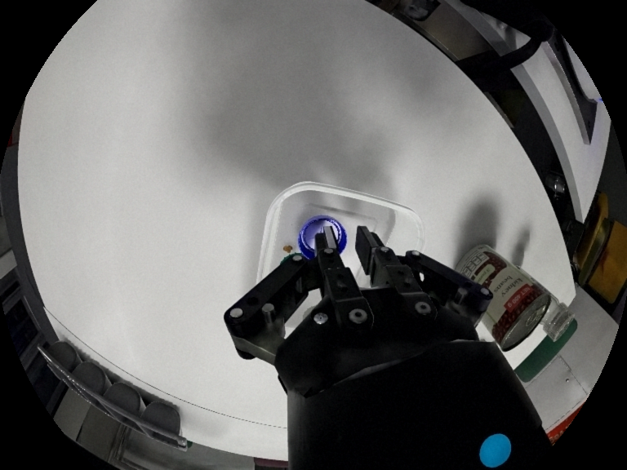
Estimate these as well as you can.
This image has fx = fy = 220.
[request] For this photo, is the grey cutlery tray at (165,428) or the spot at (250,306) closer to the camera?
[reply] spot at (250,306)
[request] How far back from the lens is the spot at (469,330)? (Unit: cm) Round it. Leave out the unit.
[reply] 7
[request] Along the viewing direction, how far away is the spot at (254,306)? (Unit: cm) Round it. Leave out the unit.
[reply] 9
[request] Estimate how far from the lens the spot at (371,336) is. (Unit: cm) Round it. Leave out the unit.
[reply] 7
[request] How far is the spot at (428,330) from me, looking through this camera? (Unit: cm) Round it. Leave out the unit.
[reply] 7
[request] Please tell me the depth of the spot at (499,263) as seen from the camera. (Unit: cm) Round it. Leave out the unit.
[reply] 18
